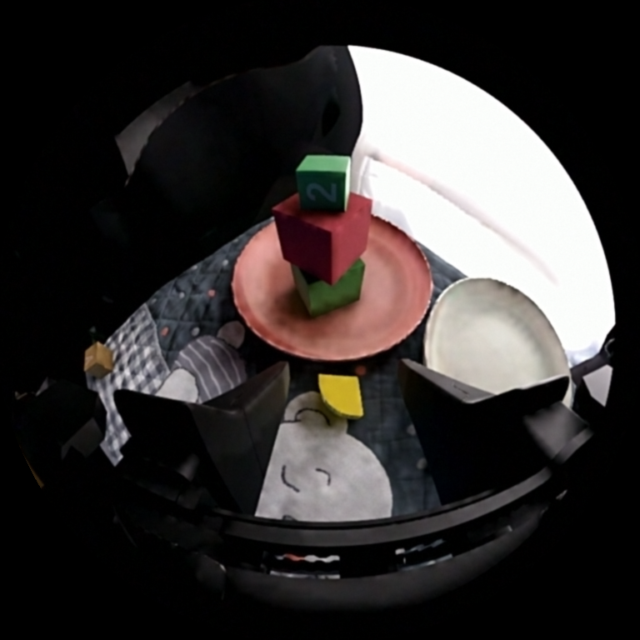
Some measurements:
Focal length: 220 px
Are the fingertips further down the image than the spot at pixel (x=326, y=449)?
No

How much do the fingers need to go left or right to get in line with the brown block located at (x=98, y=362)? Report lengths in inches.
10.6 inches to the left

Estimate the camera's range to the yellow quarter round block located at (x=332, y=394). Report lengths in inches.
5.9 inches

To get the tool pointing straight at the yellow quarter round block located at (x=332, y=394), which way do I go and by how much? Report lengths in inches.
0.2 inches to the left, 1.4 inches down

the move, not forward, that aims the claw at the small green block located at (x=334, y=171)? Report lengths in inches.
0.2 inches to the left, 4.1 inches up

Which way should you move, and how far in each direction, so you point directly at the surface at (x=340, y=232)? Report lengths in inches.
0.0 inches to the left, 2.8 inches up

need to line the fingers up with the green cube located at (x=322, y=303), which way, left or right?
Left

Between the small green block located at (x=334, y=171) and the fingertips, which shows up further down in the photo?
The fingertips

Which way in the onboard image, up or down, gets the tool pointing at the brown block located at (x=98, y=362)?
Down

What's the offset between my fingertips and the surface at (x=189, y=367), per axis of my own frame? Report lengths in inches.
5.6 inches to the left, 1.7 inches down, 2.7 inches forward

